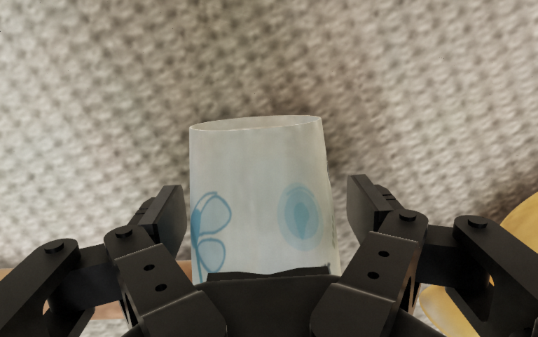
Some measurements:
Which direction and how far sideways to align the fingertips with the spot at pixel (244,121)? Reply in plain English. Maybe 1.0 cm left.
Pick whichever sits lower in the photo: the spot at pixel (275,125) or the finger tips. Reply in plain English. In the photo, the finger tips appear lower than the spot at pixel (275,125).
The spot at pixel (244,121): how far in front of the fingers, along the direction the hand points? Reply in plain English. 2.4 cm in the pointing direction.
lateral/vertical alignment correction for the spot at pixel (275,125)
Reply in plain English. Translate 0.5 cm right and 2.8 cm up.
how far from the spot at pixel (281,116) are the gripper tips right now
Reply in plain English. 4.0 cm away.
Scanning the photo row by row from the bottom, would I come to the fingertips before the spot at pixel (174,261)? No.
